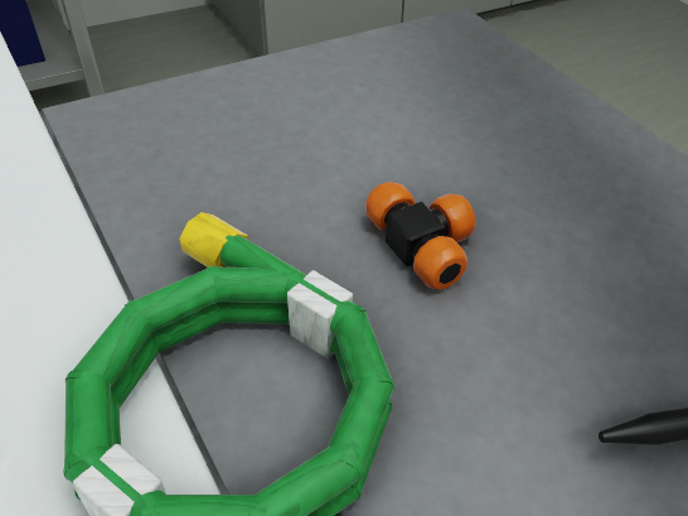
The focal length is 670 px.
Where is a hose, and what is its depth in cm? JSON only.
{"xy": [155, 321], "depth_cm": 19.7}
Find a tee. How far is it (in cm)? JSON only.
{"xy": [421, 241], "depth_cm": 23.7}
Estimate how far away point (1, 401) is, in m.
0.19
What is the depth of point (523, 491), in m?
0.19
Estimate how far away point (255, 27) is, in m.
1.68
